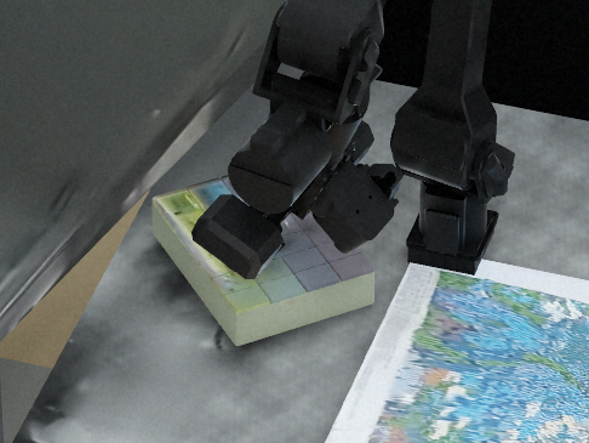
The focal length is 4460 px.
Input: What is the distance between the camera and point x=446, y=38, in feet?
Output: I'd estimate 11.9 feet.
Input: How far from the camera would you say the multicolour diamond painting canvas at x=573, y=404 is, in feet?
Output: About 11.8 feet from the camera.
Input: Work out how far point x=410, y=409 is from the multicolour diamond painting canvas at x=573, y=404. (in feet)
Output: Around 0.4 feet.
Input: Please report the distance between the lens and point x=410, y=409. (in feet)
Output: Around 11.8 feet.
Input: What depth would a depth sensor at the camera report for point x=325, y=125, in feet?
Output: The camera is 11.1 feet from point x=325, y=125.
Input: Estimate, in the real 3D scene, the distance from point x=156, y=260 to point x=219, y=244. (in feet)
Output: Best guess: 1.1 feet.
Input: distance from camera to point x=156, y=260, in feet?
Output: The camera is 12.4 feet from point x=156, y=260.
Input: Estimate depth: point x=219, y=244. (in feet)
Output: Roughly 11.3 feet from the viewpoint.
